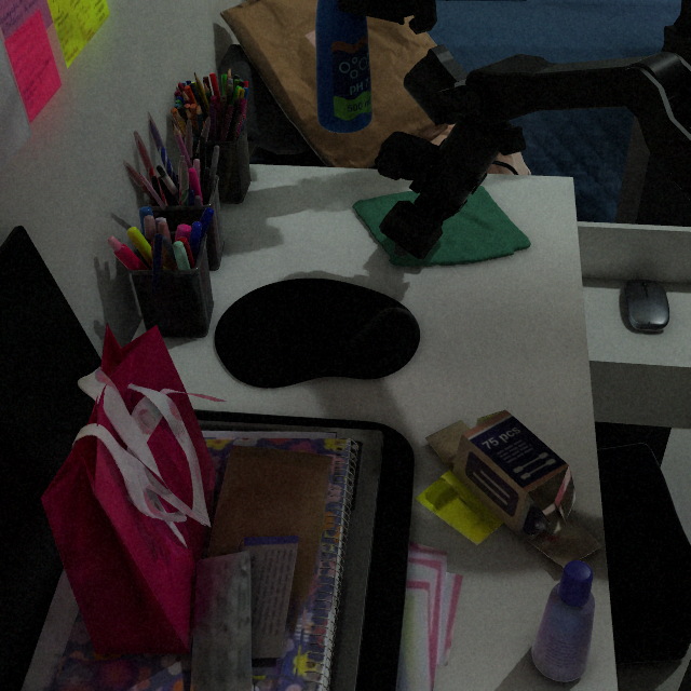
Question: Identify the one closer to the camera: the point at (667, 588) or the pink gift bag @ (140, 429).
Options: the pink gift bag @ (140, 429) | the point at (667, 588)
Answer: the pink gift bag @ (140, 429)

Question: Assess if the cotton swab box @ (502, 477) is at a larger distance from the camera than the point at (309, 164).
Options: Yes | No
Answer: No

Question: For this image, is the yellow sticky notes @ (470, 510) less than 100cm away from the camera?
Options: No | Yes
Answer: Yes

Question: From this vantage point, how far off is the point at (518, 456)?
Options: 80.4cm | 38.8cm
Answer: 80.4cm

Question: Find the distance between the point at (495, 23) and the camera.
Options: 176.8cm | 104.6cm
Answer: 176.8cm

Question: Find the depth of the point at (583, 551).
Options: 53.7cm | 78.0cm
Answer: 78.0cm

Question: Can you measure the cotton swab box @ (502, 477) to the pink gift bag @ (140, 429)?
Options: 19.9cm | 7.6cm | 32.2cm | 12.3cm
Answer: 32.2cm

